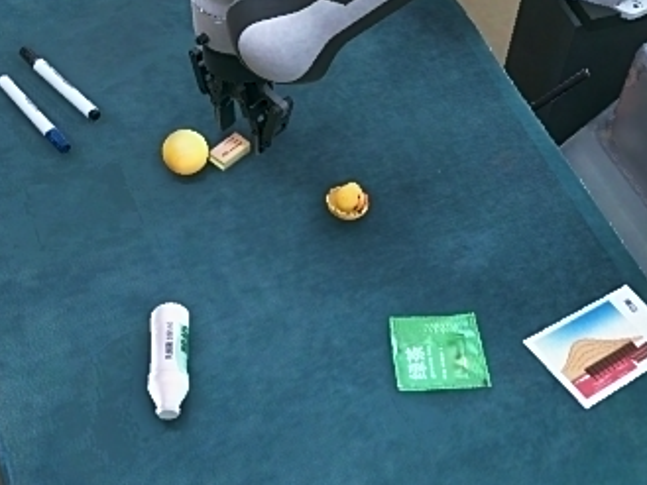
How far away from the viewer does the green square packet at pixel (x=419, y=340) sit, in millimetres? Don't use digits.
One thousand one hundred twenty millimetres

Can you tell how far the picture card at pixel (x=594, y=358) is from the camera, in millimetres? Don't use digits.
One thousand one hundred thirty-three millimetres

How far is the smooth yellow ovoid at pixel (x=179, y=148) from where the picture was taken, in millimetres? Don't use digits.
One thousand two hundred millimetres

